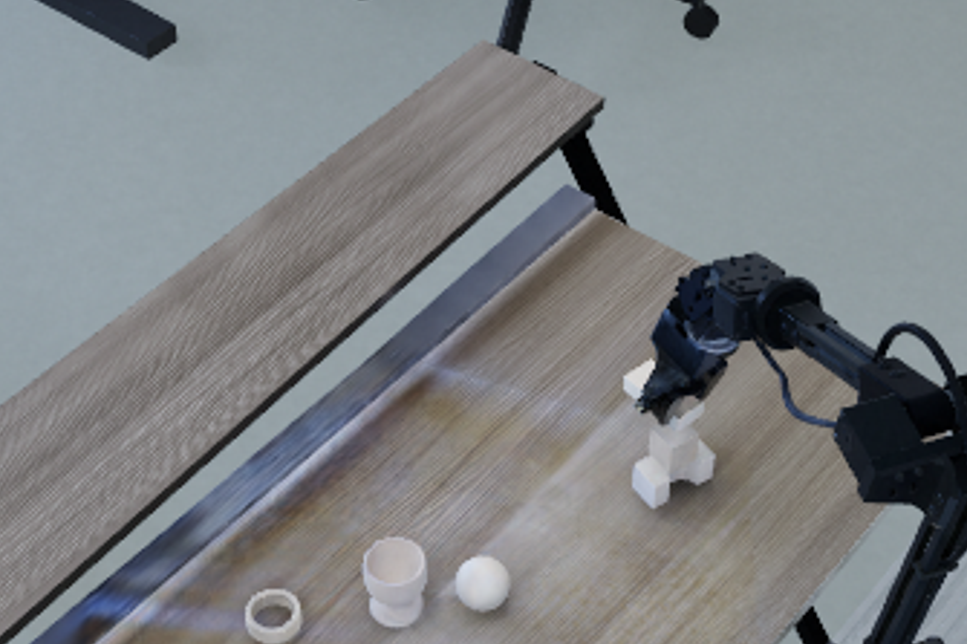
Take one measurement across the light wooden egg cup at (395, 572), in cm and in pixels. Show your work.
True size ≈ 6.9 cm
Edge pixels: (395, 537), (395, 625)
Size in the image = 625 - 537 = 88 px
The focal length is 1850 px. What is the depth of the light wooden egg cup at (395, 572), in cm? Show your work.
Distance = focal length × true size / size in the image = 1850 × 6.9 / 88 = 145.1 cm
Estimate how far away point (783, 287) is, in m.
1.20
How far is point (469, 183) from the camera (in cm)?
158.8
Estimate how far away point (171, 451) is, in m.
1.38
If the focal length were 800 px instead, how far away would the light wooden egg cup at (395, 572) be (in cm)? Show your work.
Distance = focal length × true size / size in the image = 800 × 6.9 / 88 = 62.7 cm
